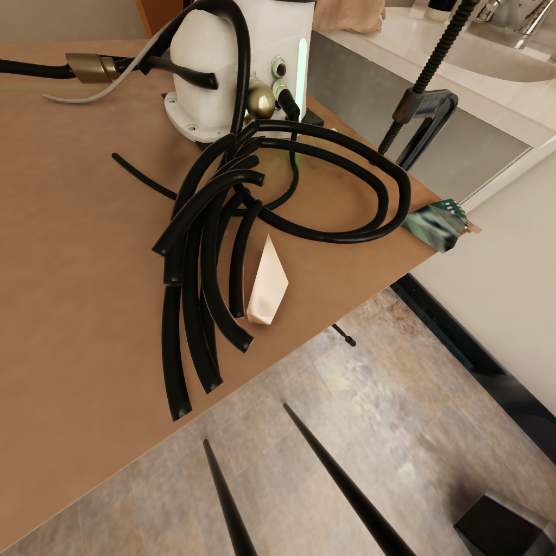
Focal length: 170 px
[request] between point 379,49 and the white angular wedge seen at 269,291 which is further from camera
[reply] Of point 379,49 and the white angular wedge seen at 269,291, the one sitting further away is point 379,49.
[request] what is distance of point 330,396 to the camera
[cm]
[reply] The z-distance from the camera to point 330,396 is 82.7cm.
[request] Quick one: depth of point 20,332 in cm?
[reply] Relative to the camera, point 20,332 sits at a depth of 12.2cm.
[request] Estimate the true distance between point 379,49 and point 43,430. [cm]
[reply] distance from point 379,49 to point 43,430 is roughly 66.1cm
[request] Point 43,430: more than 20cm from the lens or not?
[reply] no
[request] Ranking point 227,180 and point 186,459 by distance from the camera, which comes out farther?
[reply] Measured from the camera, the farther of point 227,180 and point 186,459 is point 186,459.
